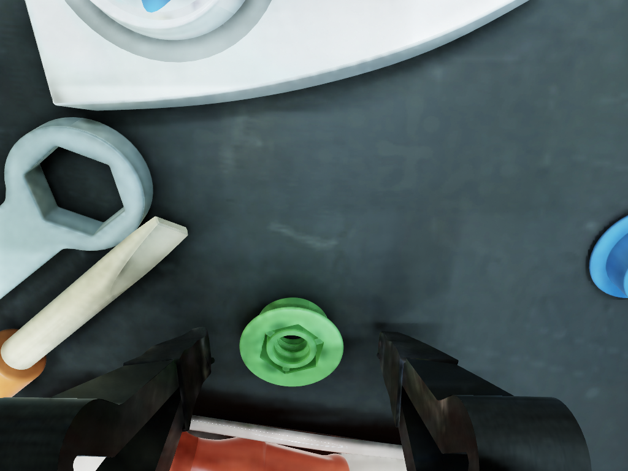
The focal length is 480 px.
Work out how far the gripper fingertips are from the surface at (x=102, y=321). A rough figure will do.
approximately 3 inches

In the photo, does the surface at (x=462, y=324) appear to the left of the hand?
no

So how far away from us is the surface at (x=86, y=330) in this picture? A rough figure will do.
approximately 7 inches

